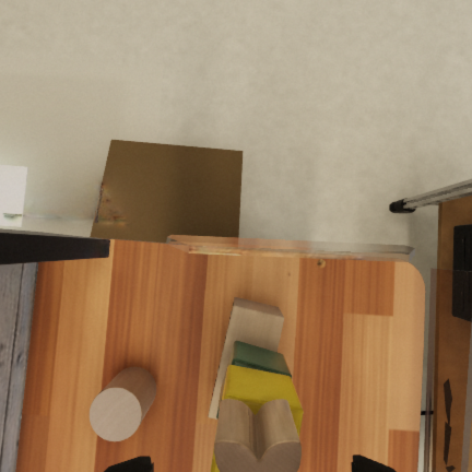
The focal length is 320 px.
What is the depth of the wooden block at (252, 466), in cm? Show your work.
Real span: about 2.3 cm
Edge pixels: (217, 468), (300, 464)
Span in the image = sqrt((300 - 217)^2 + (468 - 464)^2) = 83 px
Depth = focal length * real span / span in the image = 320 * 2.3 / 83 = 8.9 cm
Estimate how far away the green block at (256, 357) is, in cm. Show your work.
Real span: about 2.9 cm
Edge pixels: (230, 353), (287, 363)
Span in the image = sqrt((287 - 230)^2 + (363 - 353)^2) = 58 px
Depth = focal length * real span / span in the image = 320 * 2.9 / 58 = 16.0 cm
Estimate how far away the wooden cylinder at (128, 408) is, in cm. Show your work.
Real span: about 2.7 cm
Edge pixels: (106, 386), (141, 421)
Span in the image = sqrt((141 - 106)^2 + (421 - 386)^2) = 49 px
Depth = focal length * real span / span in the image = 320 * 2.7 / 49 = 17.6 cm
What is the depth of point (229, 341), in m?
0.173
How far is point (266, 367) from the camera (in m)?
0.144
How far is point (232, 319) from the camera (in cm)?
17.3
